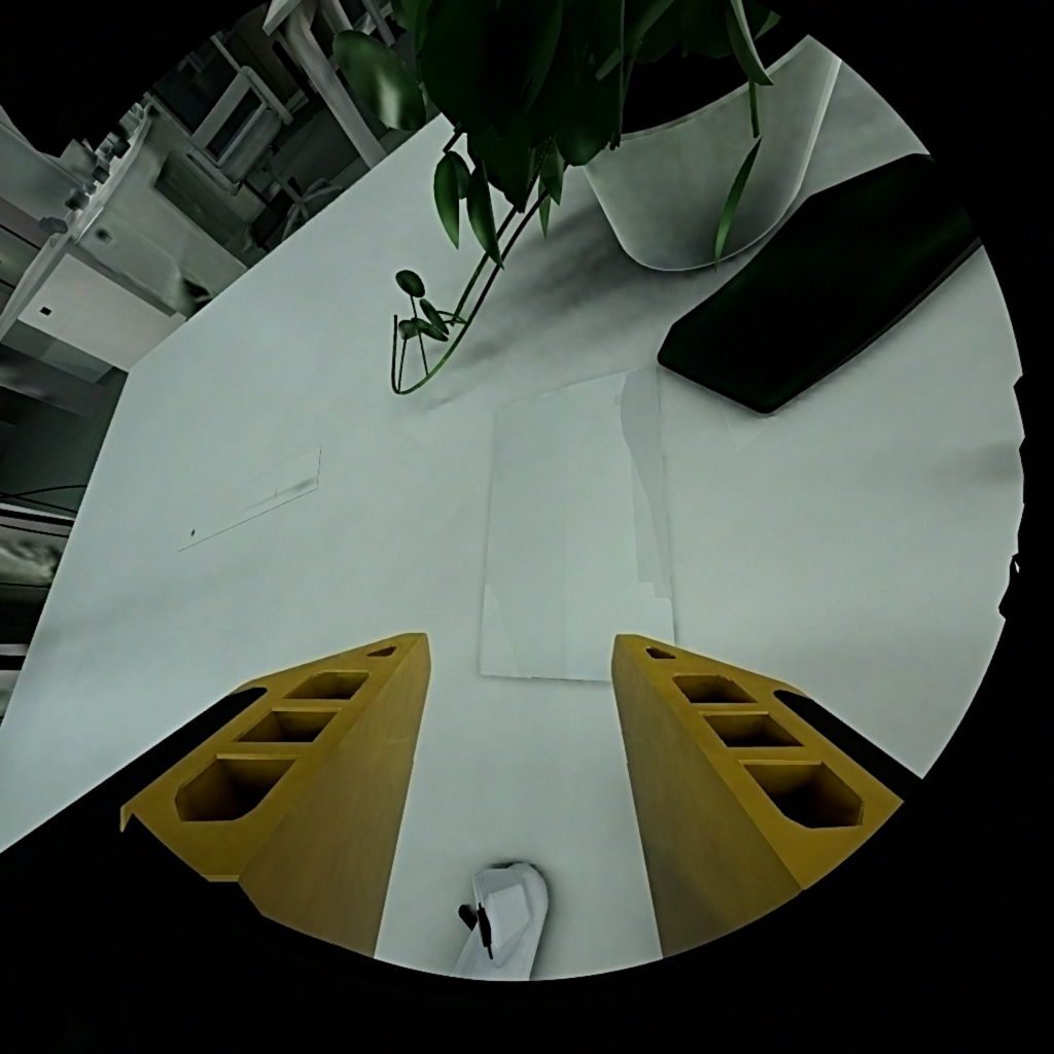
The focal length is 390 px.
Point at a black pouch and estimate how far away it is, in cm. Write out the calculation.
Location: (838, 289)
Endpoints: (773, 235), (871, 343)
Span in pixels = √((871 - 773)² + (343 - 235)²) = 146 px
True span ≈ 9.5 cm
Distance from the camera = focal length · true span / span in pixels = 390 · 9.5 / 146 = 25.4 cm
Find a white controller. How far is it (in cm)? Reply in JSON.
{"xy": [501, 903], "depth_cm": 21.4}
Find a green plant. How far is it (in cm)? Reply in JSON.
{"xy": [713, 117], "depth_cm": 22.2}
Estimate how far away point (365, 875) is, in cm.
6.5
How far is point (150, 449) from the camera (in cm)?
76.6
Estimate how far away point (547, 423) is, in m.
0.346
